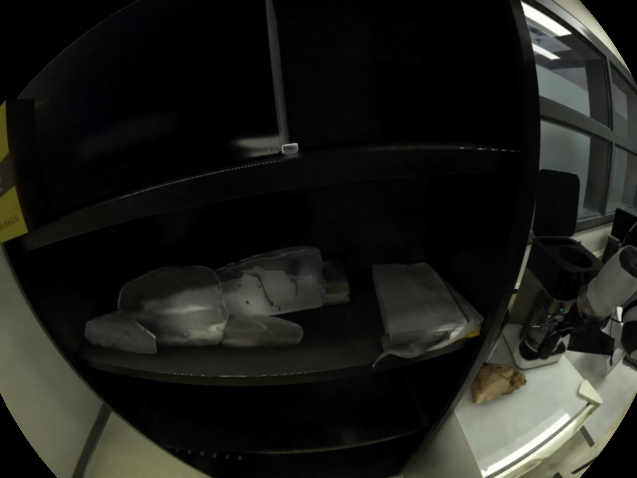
range the spot at pixel x=239, y=126 to the crumpled brown paper bag located at x=490, y=386:
0.746 metres
the spot at pixel x=191, y=294 z-depth:
0.328 metres
more remote of the crumpled brown paper bag located at x=490, y=386 and the spot at pixel x=387, y=338:
The crumpled brown paper bag located at x=490, y=386
the spot at pixel x=297, y=112 vs the spot at pixel x=239, y=126 farther:
The spot at pixel x=297, y=112
the spot at pixel x=494, y=342 depth:
0.513 metres
